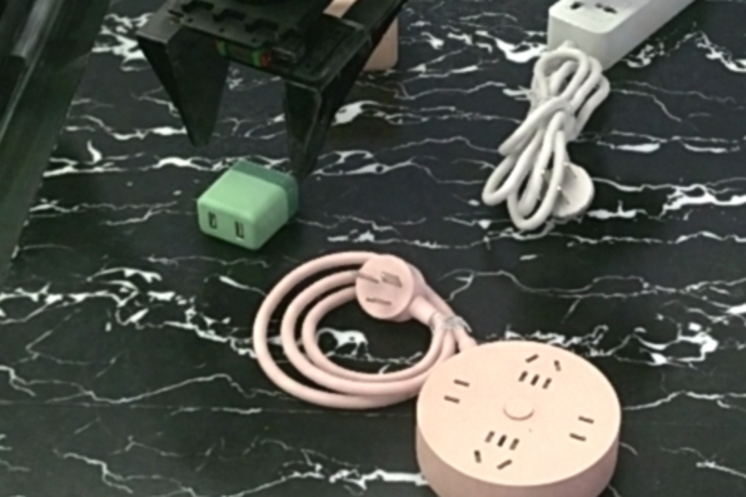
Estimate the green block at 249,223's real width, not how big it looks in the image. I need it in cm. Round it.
5 centimetres

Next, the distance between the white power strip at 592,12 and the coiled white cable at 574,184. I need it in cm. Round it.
19 centimetres

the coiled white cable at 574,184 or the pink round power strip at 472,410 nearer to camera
The pink round power strip

